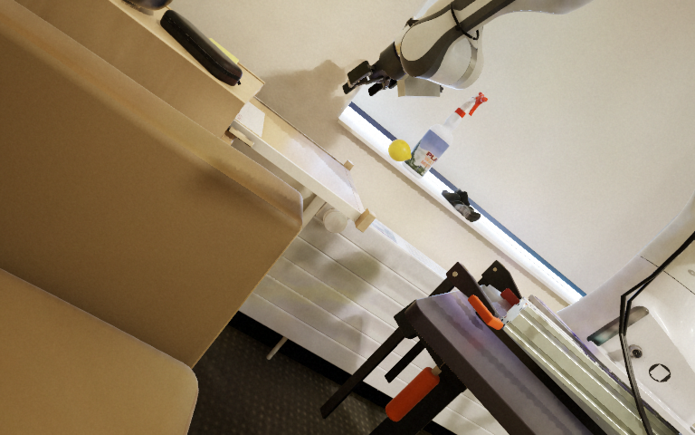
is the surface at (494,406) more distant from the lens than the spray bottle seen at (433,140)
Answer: No
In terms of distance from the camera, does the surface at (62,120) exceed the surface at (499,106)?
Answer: No
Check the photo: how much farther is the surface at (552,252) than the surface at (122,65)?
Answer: 47.9 inches
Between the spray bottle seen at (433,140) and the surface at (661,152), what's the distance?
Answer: 44.0 inches
